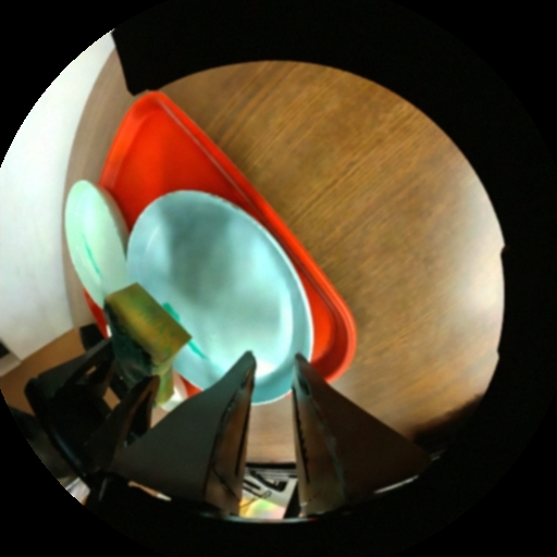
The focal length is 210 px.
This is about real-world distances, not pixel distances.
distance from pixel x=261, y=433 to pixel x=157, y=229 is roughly 27 cm
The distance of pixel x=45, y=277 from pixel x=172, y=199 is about 70 cm.
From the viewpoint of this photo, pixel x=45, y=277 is 35 cm away.
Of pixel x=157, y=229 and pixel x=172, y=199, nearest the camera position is pixel x=172, y=199.
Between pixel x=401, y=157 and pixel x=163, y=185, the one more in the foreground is pixel x=401, y=157.
